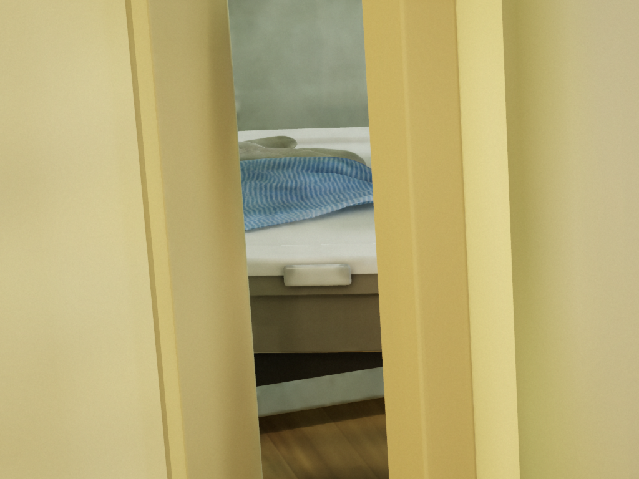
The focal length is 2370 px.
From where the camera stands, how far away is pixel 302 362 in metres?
2.942

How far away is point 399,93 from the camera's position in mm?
1482

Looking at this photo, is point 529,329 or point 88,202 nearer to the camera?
point 529,329

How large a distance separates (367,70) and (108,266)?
1.106 m

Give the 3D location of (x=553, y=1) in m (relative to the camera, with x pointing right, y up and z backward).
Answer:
(0.129, 0.131, -1.308)

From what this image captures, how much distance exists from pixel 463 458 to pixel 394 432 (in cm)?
7.0

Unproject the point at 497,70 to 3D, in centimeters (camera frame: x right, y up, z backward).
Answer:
(10.6, 10.0, -140.8)

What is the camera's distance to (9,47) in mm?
2509

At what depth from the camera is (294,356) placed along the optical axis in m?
2.937

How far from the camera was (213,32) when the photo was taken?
242.3 centimetres

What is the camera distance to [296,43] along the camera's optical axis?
143.79 inches

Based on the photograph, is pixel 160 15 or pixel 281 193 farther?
pixel 281 193

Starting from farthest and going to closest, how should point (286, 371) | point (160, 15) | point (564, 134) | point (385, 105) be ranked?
point (286, 371) > point (160, 15) > point (385, 105) > point (564, 134)

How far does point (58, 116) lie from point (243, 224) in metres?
0.237

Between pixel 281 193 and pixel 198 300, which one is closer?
pixel 198 300

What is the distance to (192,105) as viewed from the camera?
2.440m

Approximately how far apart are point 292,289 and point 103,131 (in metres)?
0.372

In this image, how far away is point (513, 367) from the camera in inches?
57.45

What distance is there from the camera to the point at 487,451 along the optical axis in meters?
1.535

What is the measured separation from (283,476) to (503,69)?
2326 mm

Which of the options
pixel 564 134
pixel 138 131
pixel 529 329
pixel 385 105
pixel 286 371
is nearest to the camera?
pixel 564 134

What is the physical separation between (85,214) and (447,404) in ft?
3.627

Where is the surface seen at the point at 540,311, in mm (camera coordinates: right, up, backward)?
(130, -43, -1401)
